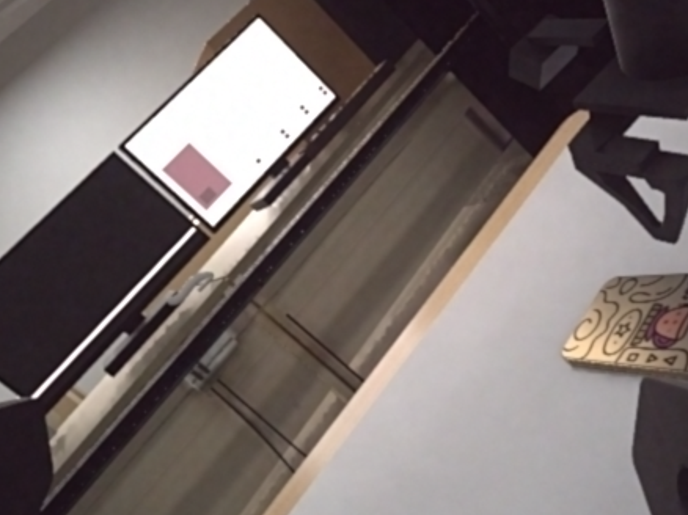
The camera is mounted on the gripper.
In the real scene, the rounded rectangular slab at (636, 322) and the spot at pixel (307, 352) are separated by 1.47 m, point to point.
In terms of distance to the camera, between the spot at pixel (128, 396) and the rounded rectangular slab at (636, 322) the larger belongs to the spot at pixel (128, 396).
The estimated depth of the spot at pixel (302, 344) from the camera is 1.87 m.
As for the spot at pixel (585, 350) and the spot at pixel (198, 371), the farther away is the spot at pixel (198, 371).
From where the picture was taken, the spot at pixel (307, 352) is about 1.87 m away.
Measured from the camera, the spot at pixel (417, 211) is 2.06 m away.
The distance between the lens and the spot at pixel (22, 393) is 1.74 m.
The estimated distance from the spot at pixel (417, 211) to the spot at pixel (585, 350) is 1.61 m.
